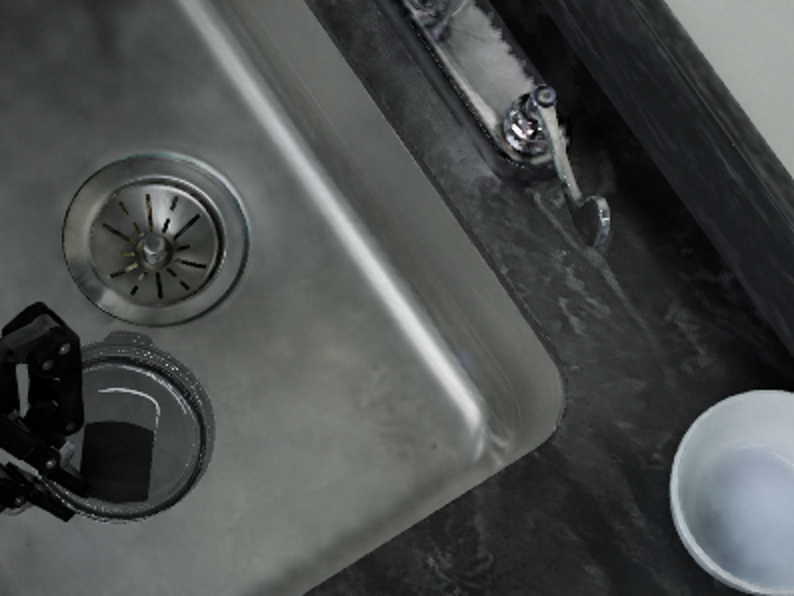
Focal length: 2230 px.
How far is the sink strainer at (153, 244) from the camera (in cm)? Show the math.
Actual span: about 8.2 cm
Edge pixels: (90, 244), (218, 244)
Span in the image = 218 - 90 = 128 px
Distance = focal length * actual span / span in the image = 2230 * 8.2 / 128 = 142.9 cm
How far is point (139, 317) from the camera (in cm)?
141.4
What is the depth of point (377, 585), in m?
1.235
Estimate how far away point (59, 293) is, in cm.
140.9
